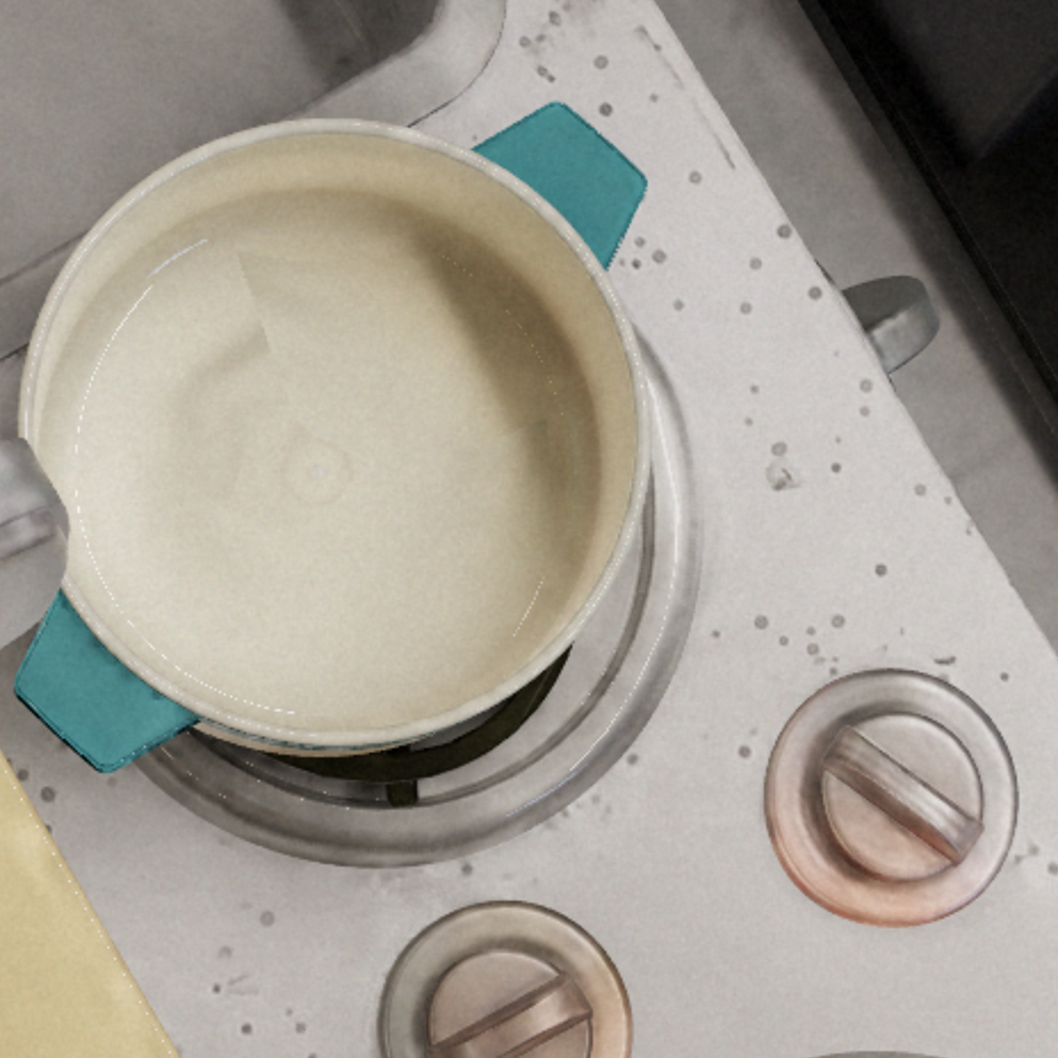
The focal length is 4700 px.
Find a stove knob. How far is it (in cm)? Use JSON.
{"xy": [904, 769], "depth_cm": 97.1}
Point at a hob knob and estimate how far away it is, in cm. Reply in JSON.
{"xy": [534, 1027], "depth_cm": 95.4}
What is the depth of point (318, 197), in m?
0.974
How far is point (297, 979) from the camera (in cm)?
97.5
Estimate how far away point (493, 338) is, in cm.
97.7
